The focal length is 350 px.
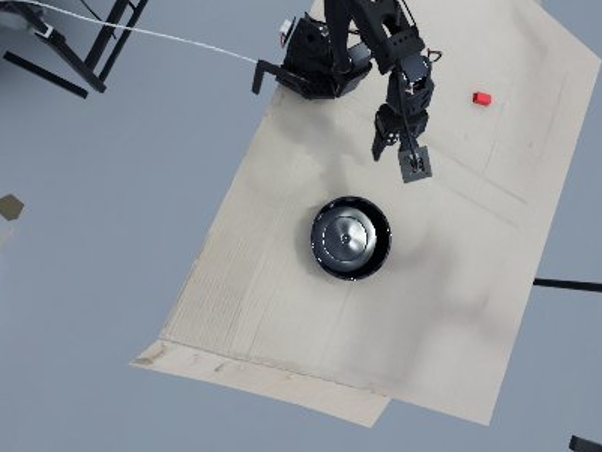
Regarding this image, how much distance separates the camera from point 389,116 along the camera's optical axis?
0.472 meters

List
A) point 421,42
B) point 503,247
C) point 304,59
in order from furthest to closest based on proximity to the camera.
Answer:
point 503,247, point 304,59, point 421,42

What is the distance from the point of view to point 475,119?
2.245 feet

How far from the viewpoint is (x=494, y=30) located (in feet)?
2.314

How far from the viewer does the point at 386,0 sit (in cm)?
39.8

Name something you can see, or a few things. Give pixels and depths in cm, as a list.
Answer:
- black round container (365,245): 62.5 cm

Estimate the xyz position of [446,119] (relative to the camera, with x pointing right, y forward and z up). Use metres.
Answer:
(0.294, 0.672, 0.217)

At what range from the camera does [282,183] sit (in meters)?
0.609

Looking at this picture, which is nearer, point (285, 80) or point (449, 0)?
point (285, 80)

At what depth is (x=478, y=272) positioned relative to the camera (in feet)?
2.182

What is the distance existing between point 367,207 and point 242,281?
9.56 inches

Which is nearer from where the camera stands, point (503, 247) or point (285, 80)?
point (285, 80)

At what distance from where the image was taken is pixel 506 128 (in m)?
0.697

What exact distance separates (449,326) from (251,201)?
1.467ft

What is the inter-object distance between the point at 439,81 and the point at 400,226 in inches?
12.04

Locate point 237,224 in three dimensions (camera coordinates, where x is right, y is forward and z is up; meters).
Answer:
(-0.098, 0.593, 0.001)

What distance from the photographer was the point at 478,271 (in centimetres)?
66.5

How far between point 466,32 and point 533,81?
197 millimetres
